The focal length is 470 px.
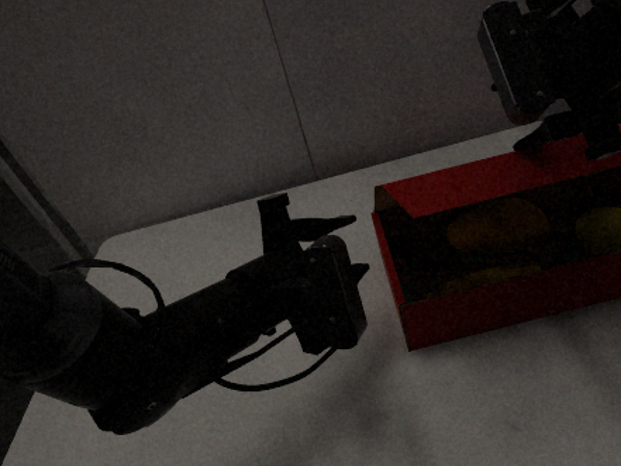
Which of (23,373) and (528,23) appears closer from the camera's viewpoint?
(23,373)

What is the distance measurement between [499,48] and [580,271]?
10.58 inches

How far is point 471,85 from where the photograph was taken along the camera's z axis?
0.73 meters

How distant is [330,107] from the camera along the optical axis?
76.0 cm

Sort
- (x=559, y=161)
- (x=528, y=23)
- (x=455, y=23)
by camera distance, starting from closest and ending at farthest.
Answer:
1. (x=528, y=23)
2. (x=559, y=161)
3. (x=455, y=23)

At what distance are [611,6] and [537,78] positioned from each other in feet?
0.20

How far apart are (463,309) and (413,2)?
18.05 inches

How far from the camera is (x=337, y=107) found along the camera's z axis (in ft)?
2.49

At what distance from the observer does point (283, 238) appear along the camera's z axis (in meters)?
0.40

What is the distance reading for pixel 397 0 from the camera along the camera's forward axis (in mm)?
654

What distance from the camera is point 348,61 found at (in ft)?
2.33

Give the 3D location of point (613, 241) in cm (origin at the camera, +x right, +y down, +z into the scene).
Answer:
(33.6, 0.8, 47.8)

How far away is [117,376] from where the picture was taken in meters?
0.28

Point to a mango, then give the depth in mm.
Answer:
(520, 233), 530 mm

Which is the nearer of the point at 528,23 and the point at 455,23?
the point at 528,23

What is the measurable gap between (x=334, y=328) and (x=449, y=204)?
15.1 centimetres

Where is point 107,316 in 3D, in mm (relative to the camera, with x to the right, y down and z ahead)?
(-105, 43, 264)

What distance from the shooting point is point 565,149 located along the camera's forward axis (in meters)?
0.40
